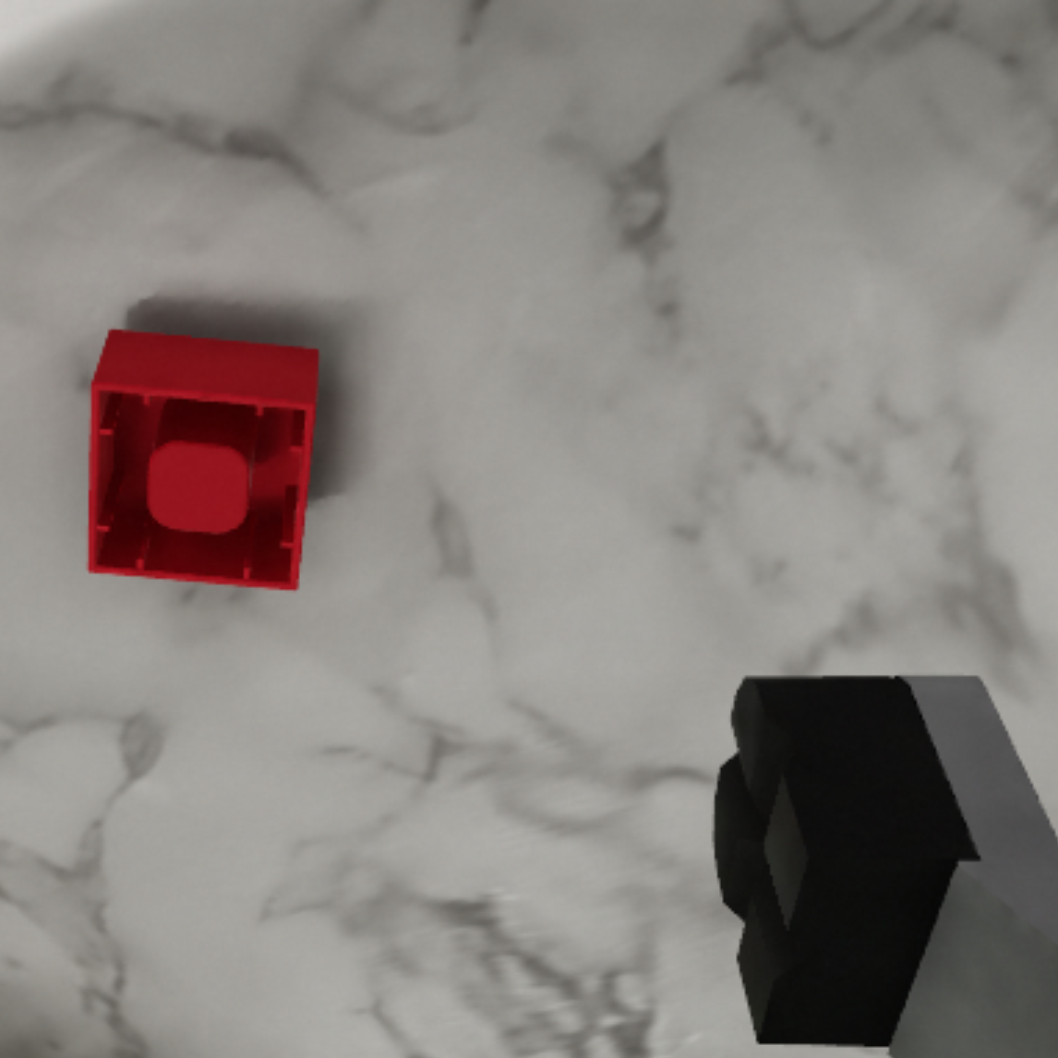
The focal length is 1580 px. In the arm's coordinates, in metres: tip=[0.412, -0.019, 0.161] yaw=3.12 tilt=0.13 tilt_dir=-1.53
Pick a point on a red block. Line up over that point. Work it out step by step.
Red block: at (192, 494)
Going straight down, the gripper lands at: (332, 133)
Error right in the image ≈ -0.020 m
Error up in the image ≈ -0.046 m
Image right, in the arm's axes = (cos(yaw), sin(yaw)) = (cos(3.12), sin(3.12)) = (-1.000, 0.022)
Image up, in the arm's axes = (-sin(yaw), cos(yaw)) = (-0.022, -1.000)
Move = error right · image right + error up · image up = -0.020 · (-1.000, 0.022) + (-0.046) · (-0.022, -1.000) = (0.021, 0.046) m
Goal = tip + move = (0.412, -0.019) + (0.021, 0.046) = (0.433, 0.027) m
Distance to move = √(0.021² + 0.046²) = 0.051 m
Lined up to begin with (within 0.02 m)? 0.051 ≥ 0.02, so no
